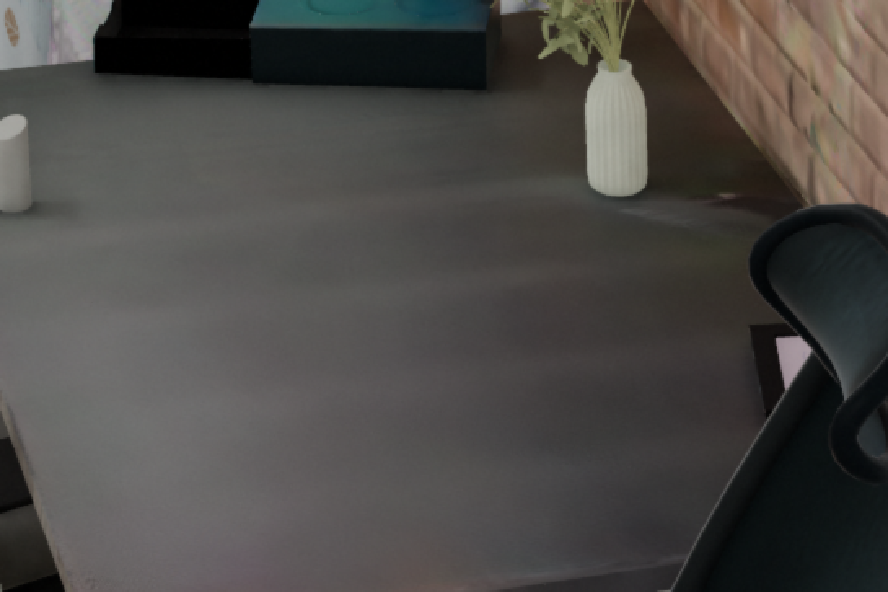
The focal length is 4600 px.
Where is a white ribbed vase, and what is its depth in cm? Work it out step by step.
Pixel: (606, 132)
Endpoints: (586, 127), (646, 127)
Size in pixels = 646 - 586 = 60 px
Physical size ≈ 5.9 cm
Distance = focal length × physical size / size in pixels = 4600 × 5.9 / 60 = 452.3 cm
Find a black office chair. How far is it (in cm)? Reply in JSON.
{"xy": [833, 473], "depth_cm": 360.5}
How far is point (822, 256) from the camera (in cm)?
349.4
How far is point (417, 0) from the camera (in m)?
4.806
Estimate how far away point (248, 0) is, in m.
4.887
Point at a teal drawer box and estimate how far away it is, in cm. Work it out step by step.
Pixel: (323, 44)
Endpoints: (97, 26), (501, 32)
Size in pixels = √((501 - 97)² + (32 - 26)²) = 404 px
Physical size ≈ 43.6 cm
Distance = focal length × physical size / size in pixels = 4600 × 43.6 / 404 = 496.4 cm
